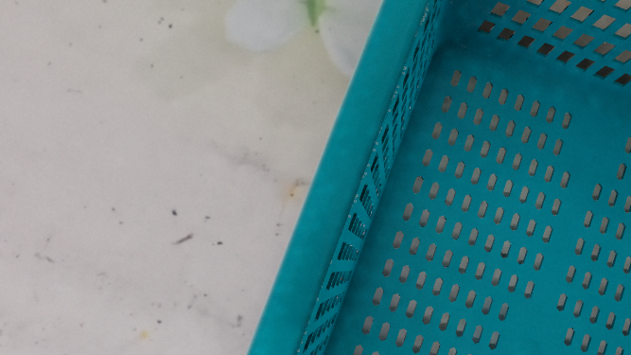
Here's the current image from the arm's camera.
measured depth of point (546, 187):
25cm.
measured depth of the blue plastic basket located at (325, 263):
14cm.
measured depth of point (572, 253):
24cm.
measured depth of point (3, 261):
24cm.
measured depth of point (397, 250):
24cm.
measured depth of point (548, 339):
24cm.
